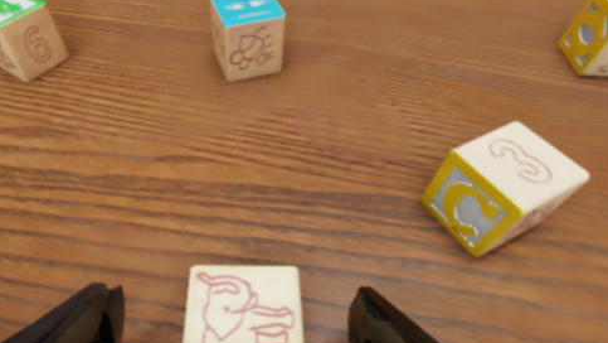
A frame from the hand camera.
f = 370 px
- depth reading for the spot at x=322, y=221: 5.8in.
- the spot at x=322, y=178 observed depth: 6.3in.
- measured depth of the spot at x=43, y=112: 6.6in.
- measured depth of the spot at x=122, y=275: 4.8in.
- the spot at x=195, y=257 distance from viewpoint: 5.1in.
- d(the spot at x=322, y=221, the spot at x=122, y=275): 3.0in.
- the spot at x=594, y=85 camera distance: 8.6in.
